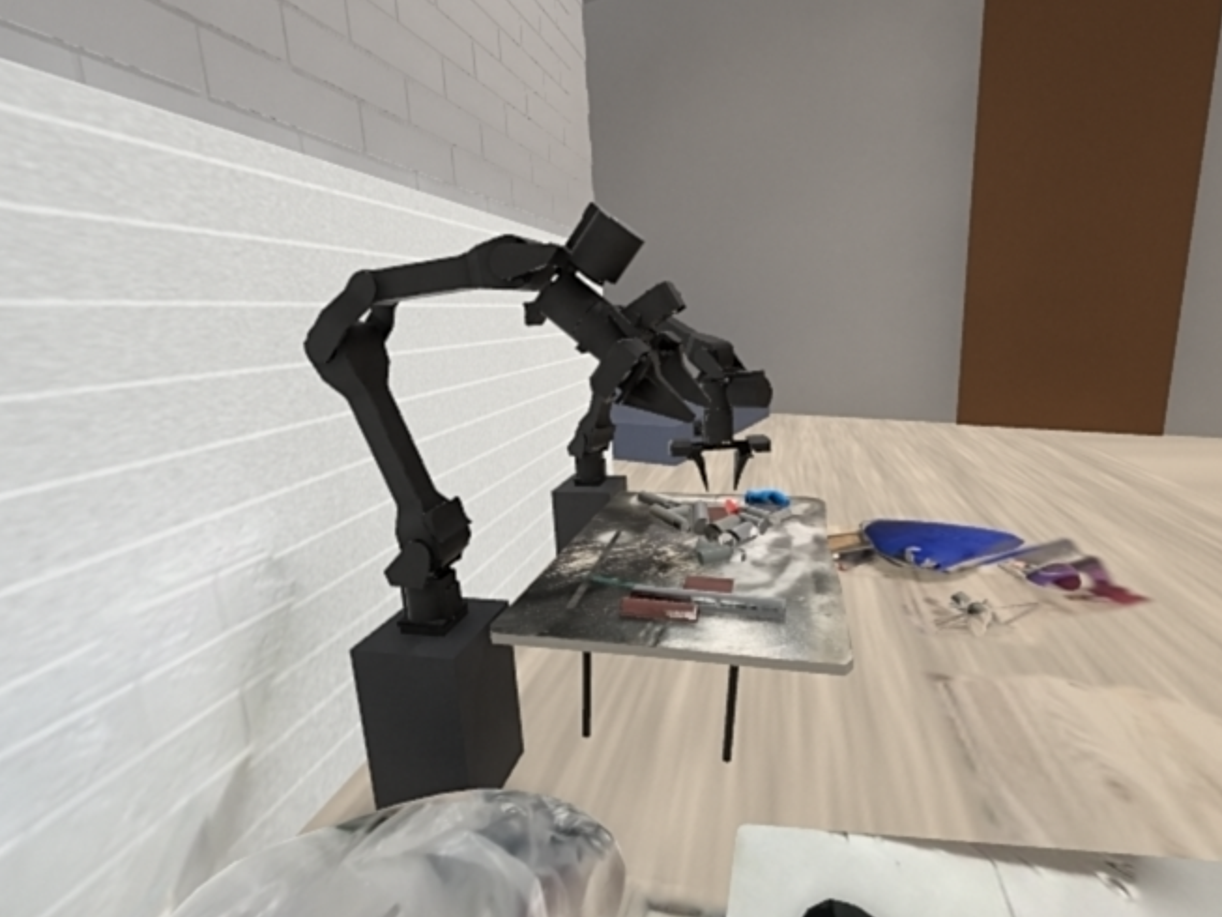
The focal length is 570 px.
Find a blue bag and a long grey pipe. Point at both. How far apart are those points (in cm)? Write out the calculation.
Blue bag: at (921, 549), depth ≈ 132.3 cm
Long grey pipe: at (775, 605), depth ≈ 71.3 cm
Offset across the image ≈ 45.4 cm
Depth offset = 132.3 - 71.3 = 61.0 cm
Distance = √(offset across the image² + depth offset²) = √(45.4² + 61.0²) = 76.0 cm
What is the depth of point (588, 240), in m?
0.572
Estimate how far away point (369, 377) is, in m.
0.676
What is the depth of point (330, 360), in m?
0.653
